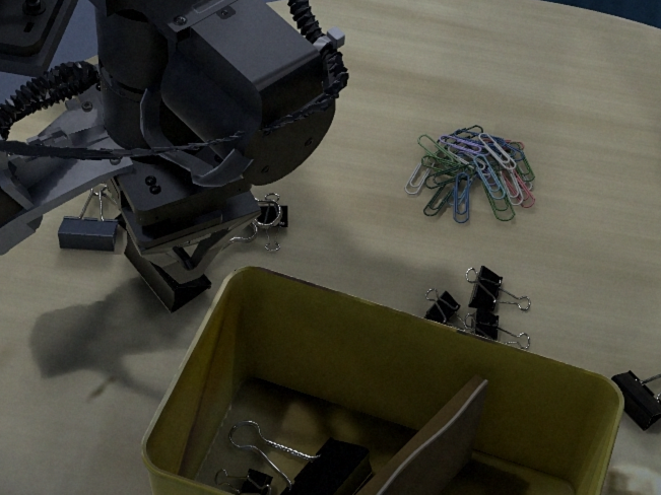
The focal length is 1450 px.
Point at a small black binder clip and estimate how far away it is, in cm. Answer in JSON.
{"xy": [258, 483], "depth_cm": 75.9}
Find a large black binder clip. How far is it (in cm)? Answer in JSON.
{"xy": [348, 469], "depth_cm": 75.9}
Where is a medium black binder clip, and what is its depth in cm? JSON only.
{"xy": [634, 398], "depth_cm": 81.3}
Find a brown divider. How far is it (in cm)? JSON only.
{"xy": [454, 433], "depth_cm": 73.2}
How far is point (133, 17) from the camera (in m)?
0.662
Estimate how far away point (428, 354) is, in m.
0.747
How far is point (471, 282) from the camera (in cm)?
85.3
